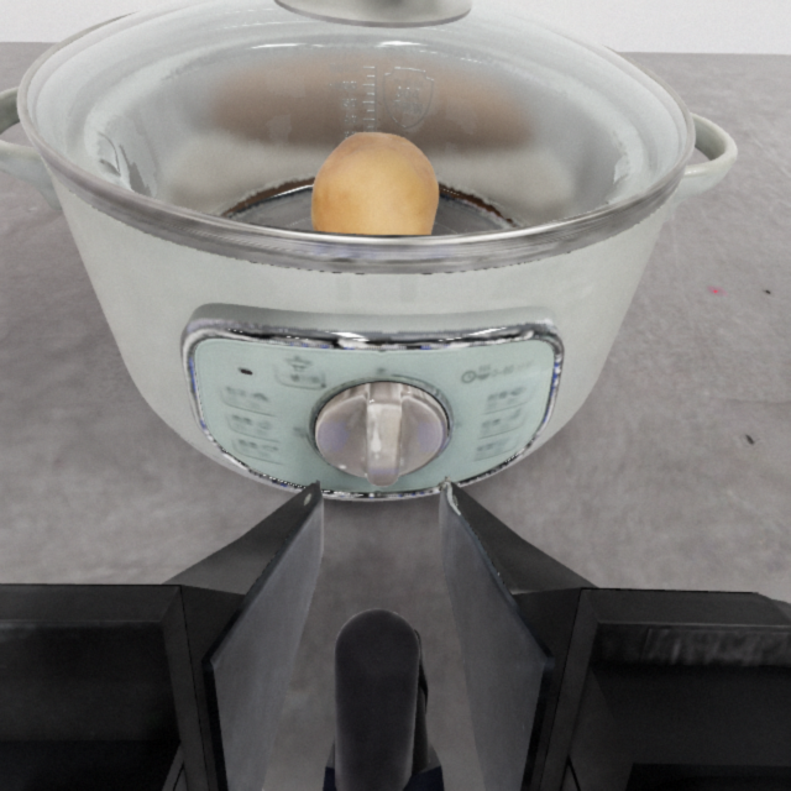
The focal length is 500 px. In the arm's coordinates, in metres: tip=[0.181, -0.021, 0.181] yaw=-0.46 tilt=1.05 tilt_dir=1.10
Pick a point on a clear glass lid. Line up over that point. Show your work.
Clear glass lid: at (173, 127)
Spot straight below the gripper: (375, 603)
Error right in the image ≈ -0.057 m
Error up in the image ≈ 0.070 m
Image right, in the arm's axes = (cos(yaw), sin(yaw)) = (cos(-0.46), sin(-0.46)) = (0.896, -0.444)
Image up, in the arm's axes = (-sin(yaw), cos(yaw)) = (0.444, 0.896)
Move = error right × image right + error up × image up = -0.057 × (0.896, -0.444) + 0.070 × (0.444, 0.896) = (-0.020, 0.088) m
New position = tip + move = (0.181, -0.021) + (-0.020, 0.088) = (0.161, 0.067) m
Length of the move = √((-0.020)² + 0.088²) = 0.090 m
Lined up before moving (within 0.02 m)? 0.090 ≥ 0.02, so no
